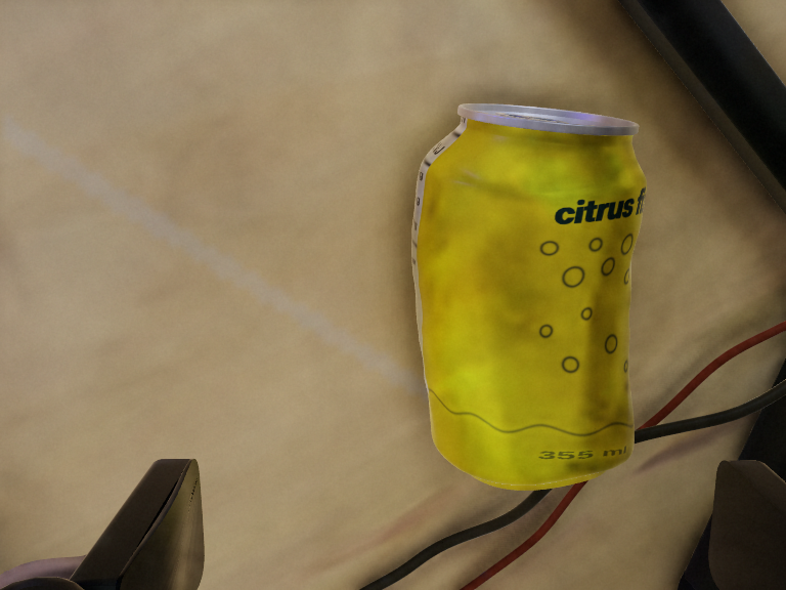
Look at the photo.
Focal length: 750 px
How close are the fingertips to the black cable at pixel (392, 578), distance-wise, in meters? Digits only. 0.187
Left or right: where is the yellow can at pixel (516, 326) relative to the jaws? right
In the gripper's camera frame: up or down to point at point (441, 502)? down
Which way should the end effector shift to line up with point (483, 563), left or right? right
Horizontal and vertical move so the jaws point at point (418, 307), in meters? left by 0.003, up by 0.006
